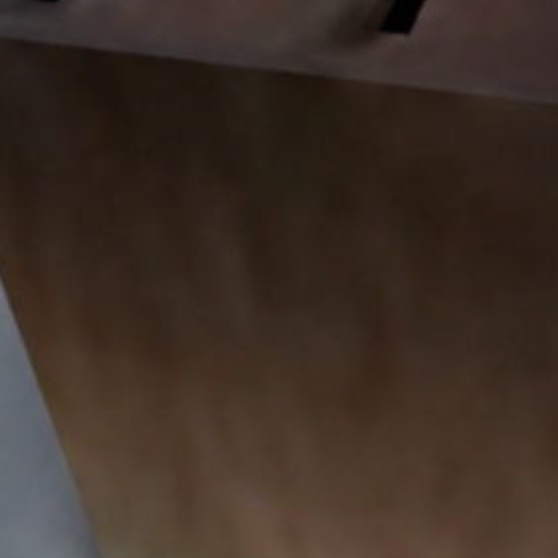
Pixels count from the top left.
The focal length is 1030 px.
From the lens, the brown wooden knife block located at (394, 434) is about 0.095 metres away.
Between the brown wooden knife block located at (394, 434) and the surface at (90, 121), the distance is 0.039 metres.
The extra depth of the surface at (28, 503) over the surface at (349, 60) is 0.074 metres.
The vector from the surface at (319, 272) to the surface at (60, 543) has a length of 0.075 metres.
